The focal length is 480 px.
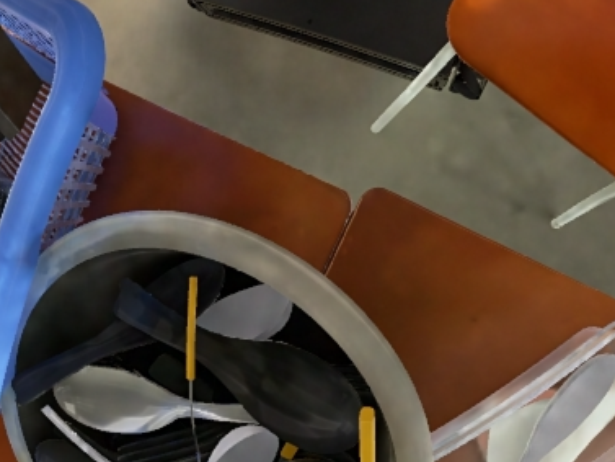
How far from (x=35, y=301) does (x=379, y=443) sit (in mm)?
229

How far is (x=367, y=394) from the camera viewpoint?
26.8 cm

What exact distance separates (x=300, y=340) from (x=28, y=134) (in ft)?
0.885

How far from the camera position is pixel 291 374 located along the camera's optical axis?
0.770 ft

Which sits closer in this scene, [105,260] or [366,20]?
[105,260]

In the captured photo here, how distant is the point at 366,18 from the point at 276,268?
71.4 centimetres

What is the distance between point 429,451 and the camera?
0.691ft

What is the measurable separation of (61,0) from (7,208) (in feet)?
0.345

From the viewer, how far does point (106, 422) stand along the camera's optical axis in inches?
10.73

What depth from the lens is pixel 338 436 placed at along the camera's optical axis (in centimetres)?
21.4

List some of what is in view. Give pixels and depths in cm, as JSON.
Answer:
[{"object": "blue basket", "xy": [72, 82], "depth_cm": 19.9}, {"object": "black spoon", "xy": [274, 384], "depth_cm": 23.8}]

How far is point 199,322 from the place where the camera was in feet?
0.959

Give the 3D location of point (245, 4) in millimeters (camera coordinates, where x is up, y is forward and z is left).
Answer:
(426, 836, 129)

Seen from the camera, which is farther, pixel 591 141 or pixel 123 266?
pixel 591 141

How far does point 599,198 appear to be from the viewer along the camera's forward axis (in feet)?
2.197

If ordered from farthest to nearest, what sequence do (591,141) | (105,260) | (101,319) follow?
(591,141) > (101,319) > (105,260)

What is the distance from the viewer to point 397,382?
21.0 cm

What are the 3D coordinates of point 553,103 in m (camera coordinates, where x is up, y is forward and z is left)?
(0.170, 0.573, -0.334)
